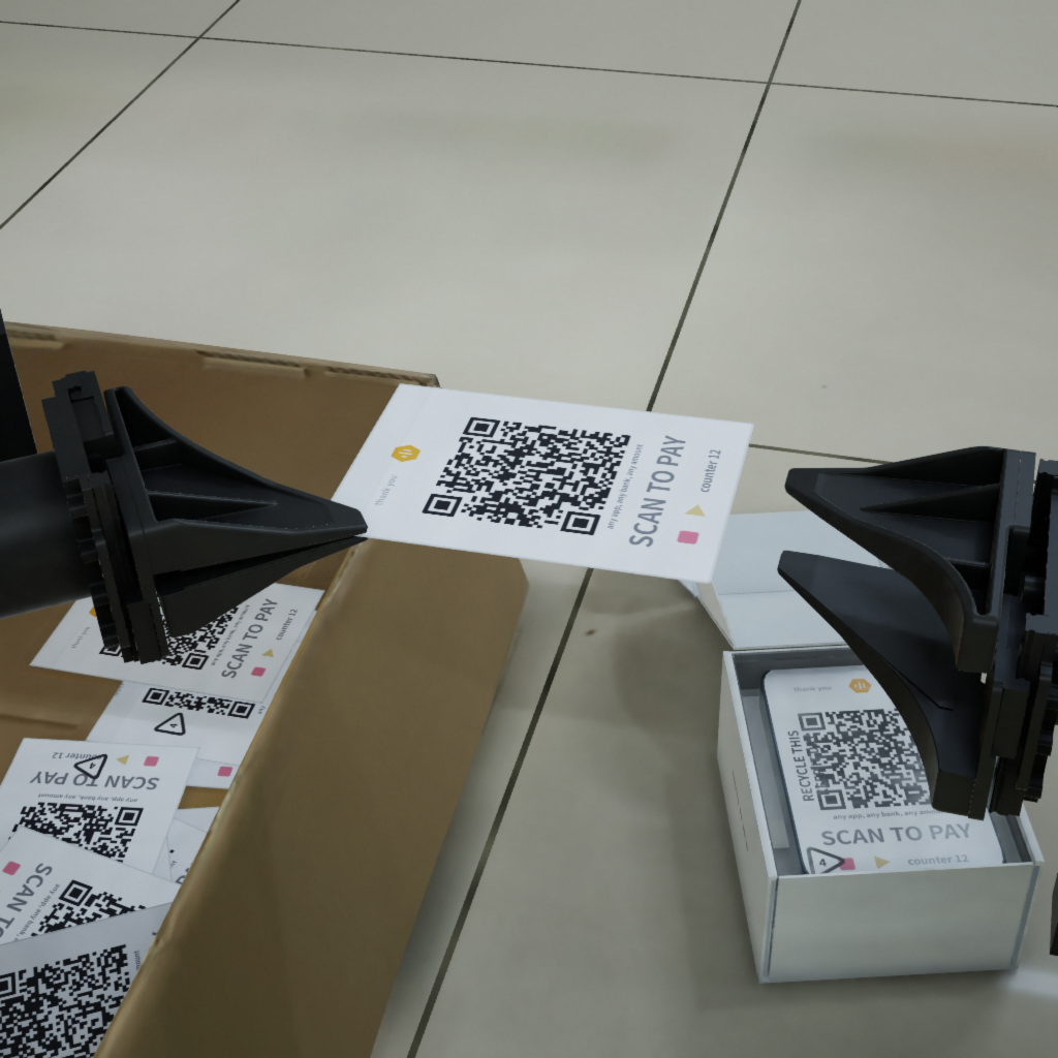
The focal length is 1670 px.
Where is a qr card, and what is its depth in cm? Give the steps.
Position in the image: (662, 512)
Endpoints: (358, 453), (732, 503)
Span in pixels = sqrt((732 - 358)^2 + (503 - 453)^2) = 377 px
Physical span: about 14.9 cm
Depth = focal length * physical span / span in pixels = 1670 * 14.9 / 377 = 66.0 cm
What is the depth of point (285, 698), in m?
0.734
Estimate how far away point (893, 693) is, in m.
0.588
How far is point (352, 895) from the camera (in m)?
0.754
